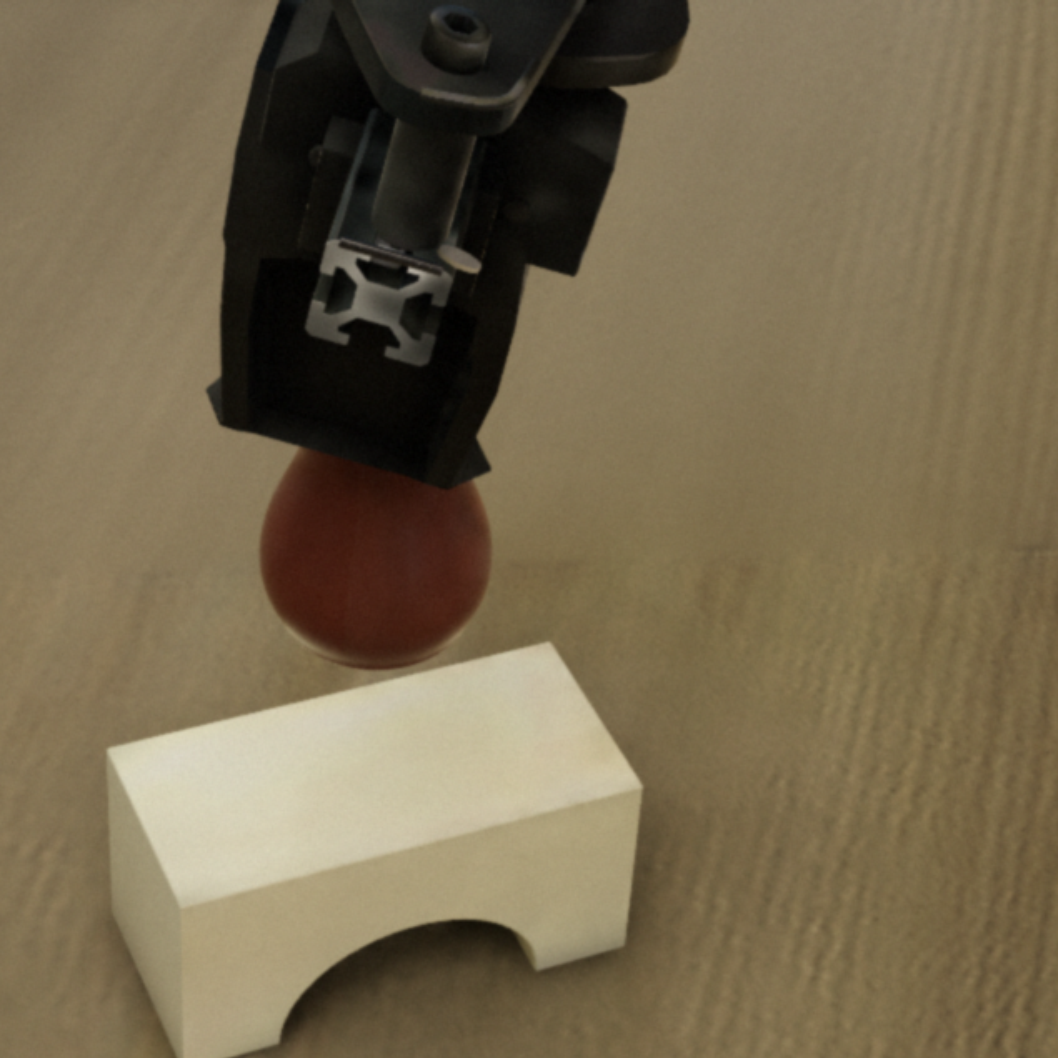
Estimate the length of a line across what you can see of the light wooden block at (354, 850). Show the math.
Physical span ~ 6.9 cm
Edges: (115, 918), (634, 772)
Span in the image = sqrt((634 - 115)**2 + (918 - 772)**2) = 539 px
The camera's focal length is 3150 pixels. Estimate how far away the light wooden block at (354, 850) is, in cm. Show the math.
Depth = focal length * physical span / span in the image = 3150 * 6.9 / 539 = 40.3 cm
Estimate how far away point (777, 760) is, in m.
0.442
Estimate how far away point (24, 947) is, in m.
0.405
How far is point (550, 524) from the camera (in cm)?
47.9
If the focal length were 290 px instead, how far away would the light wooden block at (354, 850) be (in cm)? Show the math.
Depth = focal length * physical span / span in the image = 290 * 6.9 / 539 = 3.7 cm
